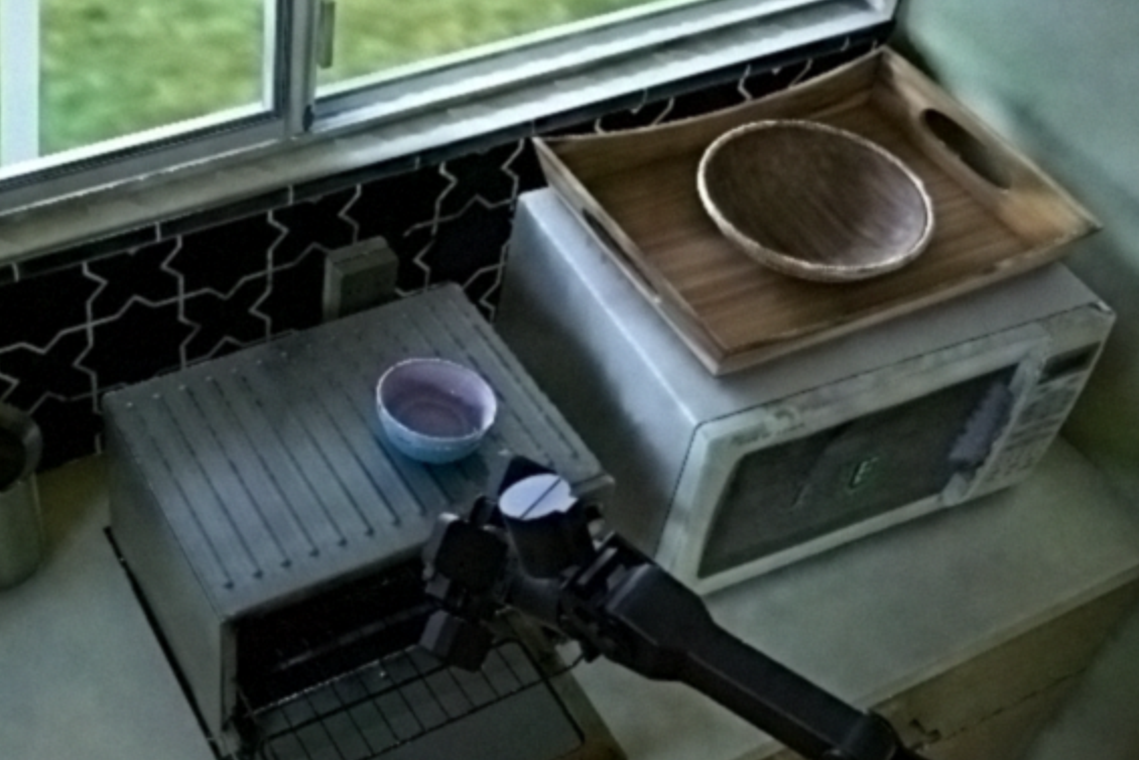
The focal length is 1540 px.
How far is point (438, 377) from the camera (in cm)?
154.7
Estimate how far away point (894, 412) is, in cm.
158.3
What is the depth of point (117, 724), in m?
1.566
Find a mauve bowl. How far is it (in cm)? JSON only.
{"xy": [434, 420], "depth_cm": 152.5}
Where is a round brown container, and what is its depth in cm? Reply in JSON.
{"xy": [875, 208], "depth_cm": 169.5}
